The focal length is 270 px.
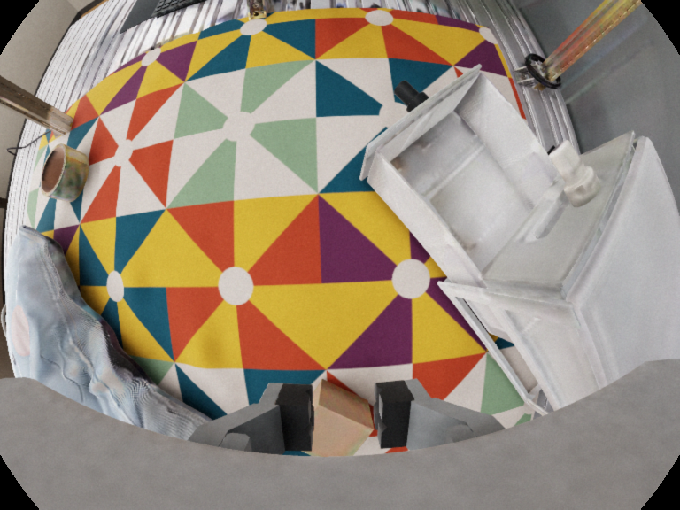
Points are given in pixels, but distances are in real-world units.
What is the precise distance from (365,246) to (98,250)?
37.1 cm

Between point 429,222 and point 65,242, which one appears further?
point 65,242

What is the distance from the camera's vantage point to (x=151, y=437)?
0.109ft

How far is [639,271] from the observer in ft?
0.283

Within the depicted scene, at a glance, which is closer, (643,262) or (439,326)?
(643,262)

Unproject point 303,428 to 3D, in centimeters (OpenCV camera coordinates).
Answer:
(-1.1, 5.0, 6.7)

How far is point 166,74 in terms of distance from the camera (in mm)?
291

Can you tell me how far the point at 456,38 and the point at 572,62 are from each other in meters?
0.180

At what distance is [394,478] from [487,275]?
17.0 centimetres

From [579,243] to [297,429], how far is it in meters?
0.150

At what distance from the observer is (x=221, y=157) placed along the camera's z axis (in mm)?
286

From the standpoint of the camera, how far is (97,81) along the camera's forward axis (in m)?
0.296

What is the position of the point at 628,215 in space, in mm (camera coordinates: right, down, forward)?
(157, -21, 87)

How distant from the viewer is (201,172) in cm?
28.5

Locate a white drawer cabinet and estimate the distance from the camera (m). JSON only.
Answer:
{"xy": [574, 220], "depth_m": 0.118}

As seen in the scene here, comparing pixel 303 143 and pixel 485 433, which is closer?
pixel 485 433

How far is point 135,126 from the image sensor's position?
11.27 inches

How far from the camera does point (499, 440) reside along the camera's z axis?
0.034 m
